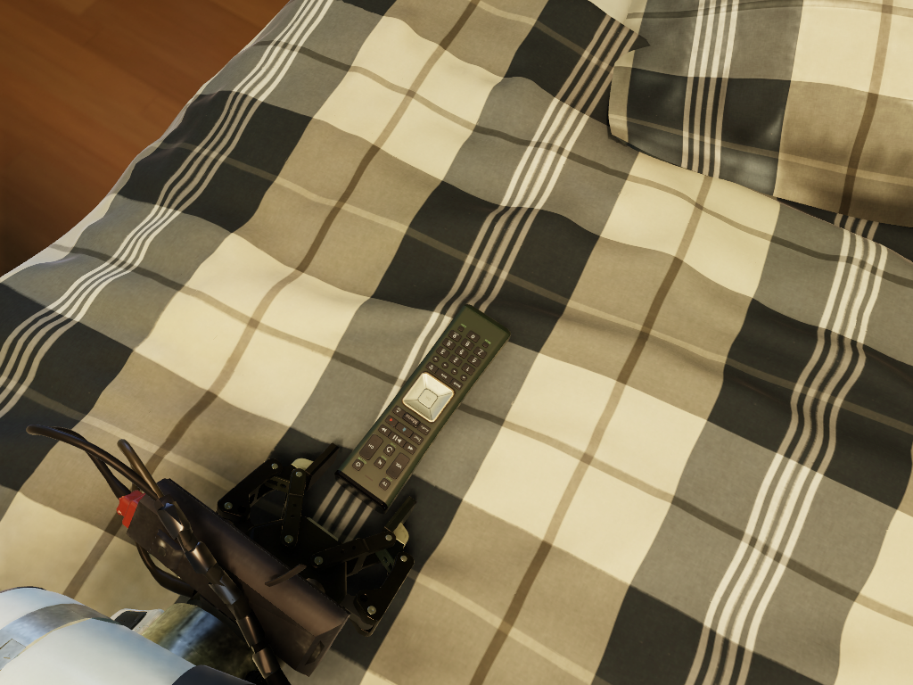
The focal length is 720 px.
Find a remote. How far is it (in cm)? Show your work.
Location: (398, 444)
Edges: (357, 497), (487, 314)
Size in pixels = √((487 - 357)² + (497 - 314)²) = 224 px
True size ≈ 18.8 cm
Distance = focal length × true size / size in pixels = 720 × 18.8 / 224 = 60.4 cm
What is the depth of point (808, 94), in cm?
72.6
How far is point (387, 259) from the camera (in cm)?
66.6
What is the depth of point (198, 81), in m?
1.49
